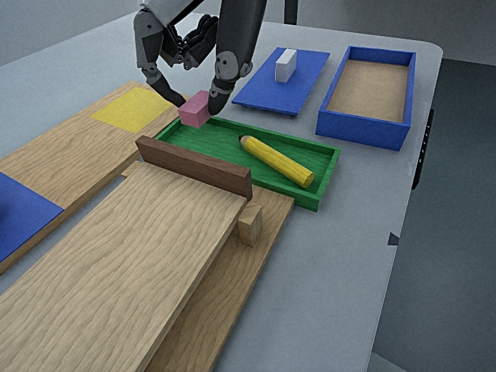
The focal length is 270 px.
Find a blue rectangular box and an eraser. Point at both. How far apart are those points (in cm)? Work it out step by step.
Blue rectangular box: at (363, 83), depth ~ 30.5 cm
Eraser: at (195, 113), depth ~ 22.4 cm
Gap in the image plane ~ 18.2 cm
Depth gap = 30.5 - 22.4 = 8.1 cm
Straight-line distance = sqrt(gap in the image plane**2 + depth gap**2) = sqrt(18.2**2 + 8.1**2) = 19.9 cm
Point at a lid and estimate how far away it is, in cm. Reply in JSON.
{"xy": [291, 75], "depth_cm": 33.1}
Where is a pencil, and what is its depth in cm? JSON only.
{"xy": [277, 161], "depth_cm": 21.8}
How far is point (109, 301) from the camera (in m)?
0.130
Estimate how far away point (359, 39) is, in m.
0.417
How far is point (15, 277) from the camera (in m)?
0.185
